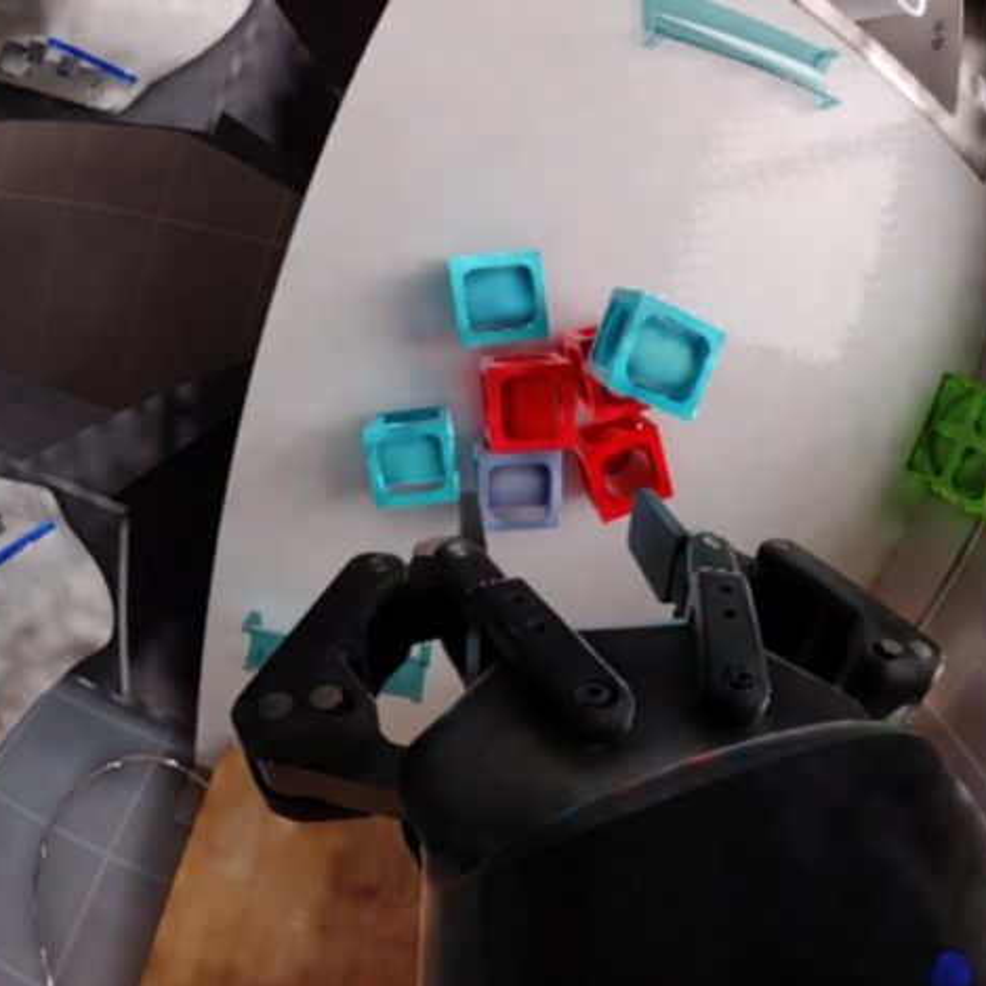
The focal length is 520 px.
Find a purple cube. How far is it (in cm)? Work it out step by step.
Position in the image: (499, 484)
Opposite edges: (475, 483), (560, 483)
Apparent span = 560 - 475 = 85 px
True span: about 4.6 cm
Distance = focal length * true span / apparent span = 520 * 4.6 / 85 = 28.1 cm
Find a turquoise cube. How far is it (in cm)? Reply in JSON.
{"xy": [650, 333], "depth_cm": 20.8}
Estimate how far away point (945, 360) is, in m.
0.275
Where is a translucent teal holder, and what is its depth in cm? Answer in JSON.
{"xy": [713, 30], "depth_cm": 19.7}
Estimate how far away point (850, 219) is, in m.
0.244
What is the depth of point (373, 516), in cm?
33.6
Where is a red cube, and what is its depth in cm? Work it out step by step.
Position in the image: (535, 383)
Opposite edges: (483, 404), (573, 399)
Apparent span = sqrt((573 - 483)^2 + (404 - 399)^2) = 90 px
True span: about 4.6 cm
Distance = focal length * true span / apparent span = 520 * 4.6 / 90 = 26.6 cm
